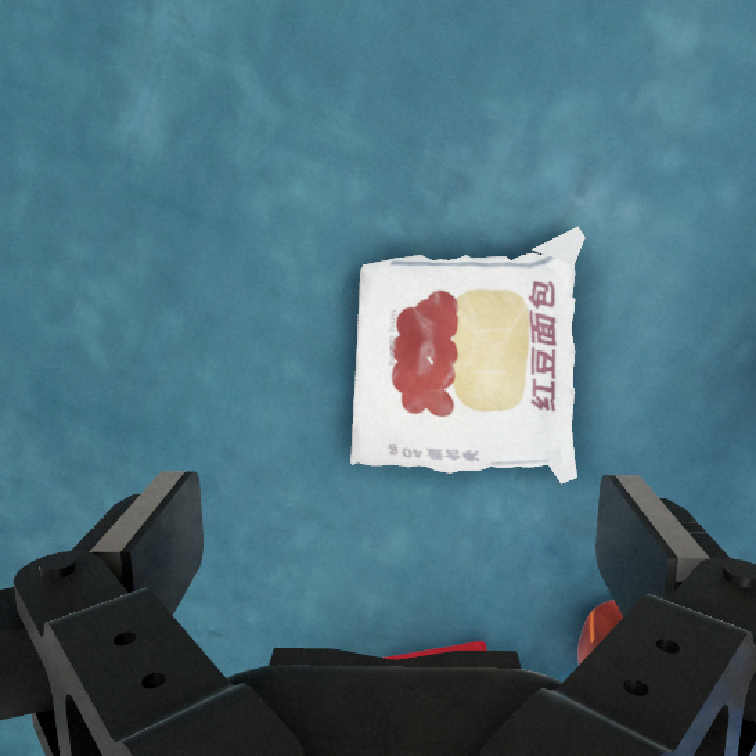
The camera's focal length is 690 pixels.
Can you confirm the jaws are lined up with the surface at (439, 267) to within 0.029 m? no
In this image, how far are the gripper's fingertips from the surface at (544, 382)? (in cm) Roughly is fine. 15 cm
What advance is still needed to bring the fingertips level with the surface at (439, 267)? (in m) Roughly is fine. 0.13 m
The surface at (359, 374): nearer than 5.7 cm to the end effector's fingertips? no
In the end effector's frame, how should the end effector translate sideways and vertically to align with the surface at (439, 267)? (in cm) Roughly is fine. right: 2 cm, up: 4 cm
